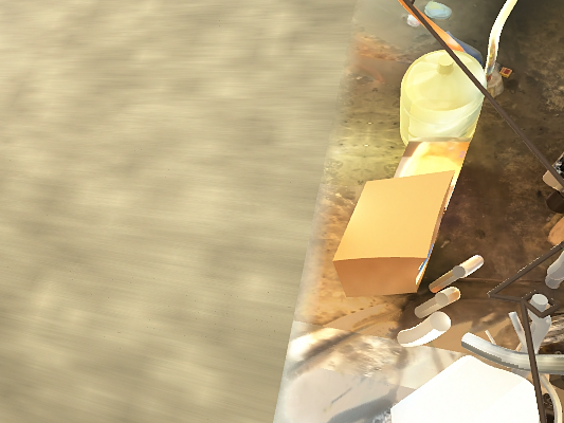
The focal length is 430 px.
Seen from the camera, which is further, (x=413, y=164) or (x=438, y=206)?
(x=413, y=164)

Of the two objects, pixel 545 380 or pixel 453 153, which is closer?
pixel 545 380

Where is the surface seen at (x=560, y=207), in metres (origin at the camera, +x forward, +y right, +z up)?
(1.769, 1.130, 0.015)

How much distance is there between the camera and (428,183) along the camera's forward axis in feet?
4.706

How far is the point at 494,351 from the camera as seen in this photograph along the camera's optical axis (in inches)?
49.57

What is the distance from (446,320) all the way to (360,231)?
381mm

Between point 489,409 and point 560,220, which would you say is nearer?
point 489,409

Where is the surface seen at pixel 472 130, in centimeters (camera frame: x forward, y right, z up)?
(191.0, 84.3, 35.5)

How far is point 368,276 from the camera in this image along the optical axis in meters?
1.572

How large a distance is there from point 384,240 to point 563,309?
806mm

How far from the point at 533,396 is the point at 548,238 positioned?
0.769 meters

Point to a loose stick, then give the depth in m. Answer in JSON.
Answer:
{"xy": [499, 24], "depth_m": 1.784}

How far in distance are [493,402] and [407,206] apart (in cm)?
62.5

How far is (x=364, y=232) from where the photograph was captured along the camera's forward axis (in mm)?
1415

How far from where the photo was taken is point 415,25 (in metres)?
2.379

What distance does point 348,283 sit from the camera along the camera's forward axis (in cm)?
166.4

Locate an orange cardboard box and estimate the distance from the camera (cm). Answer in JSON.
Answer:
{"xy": [382, 249], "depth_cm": 137.9}

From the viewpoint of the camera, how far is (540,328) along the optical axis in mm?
1249

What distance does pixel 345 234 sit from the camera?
1.427 meters
